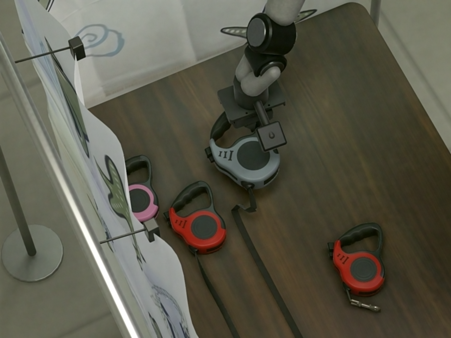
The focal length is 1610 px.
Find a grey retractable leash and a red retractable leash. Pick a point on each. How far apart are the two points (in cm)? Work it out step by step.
Grey retractable leash: pixel (258, 173), depth ~ 271.4 cm
Red retractable leash: pixel (200, 223), depth ~ 275.3 cm
Offset in the image plane ~ 13.0 cm
Depth offset = 275.3 - 271.4 = 3.9 cm
Total distance = sqrt(offset in the image plane**2 + depth offset**2) = sqrt(13.0**2 + 3.9**2) = 13.6 cm
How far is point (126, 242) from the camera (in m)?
2.082
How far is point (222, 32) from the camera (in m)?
2.904
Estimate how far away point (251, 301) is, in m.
2.724
